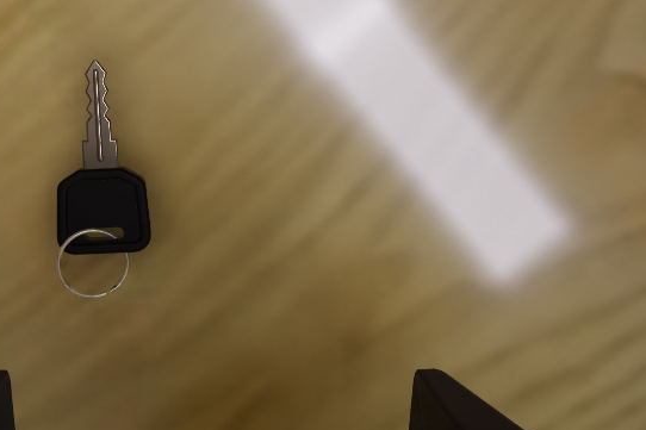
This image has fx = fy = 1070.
[request] camera to the black key at (88, 203) distance pls
[reply] 24.2 centimeters
[request] camera to the spot at pixel (134, 181) distance pls
[reply] 24.0 centimeters
[request] camera to the spot at pixel (134, 186) distance pls
[reply] 24.1 centimeters
[request] camera to the spot at pixel (146, 215) distance pls
[reply] 24.1 centimeters
[request] which way to nudge the arm for the spot at pixel (134, 186), left or right
[reply] Left
[request] sideways offset the black key at (88, 203) vs gripper
[reply] 2.8 centimeters left
